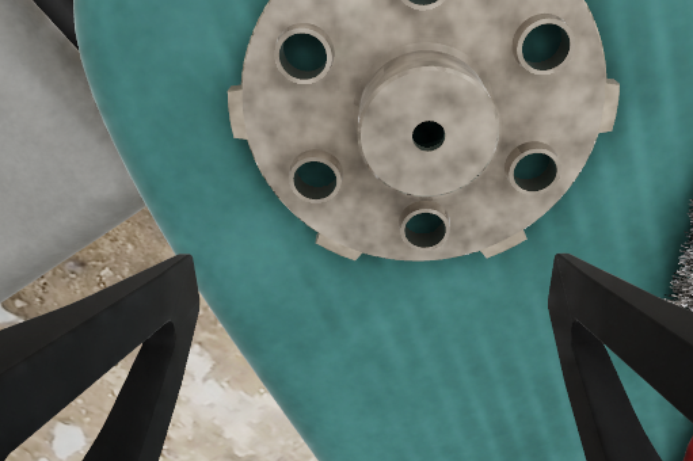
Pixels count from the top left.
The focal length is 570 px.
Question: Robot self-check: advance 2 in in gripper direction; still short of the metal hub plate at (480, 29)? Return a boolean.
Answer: True

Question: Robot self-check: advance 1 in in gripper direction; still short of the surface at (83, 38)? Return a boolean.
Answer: True

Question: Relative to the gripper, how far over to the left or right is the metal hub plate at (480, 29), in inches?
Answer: right by 1.3

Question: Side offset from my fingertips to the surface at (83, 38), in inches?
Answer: left by 3.9

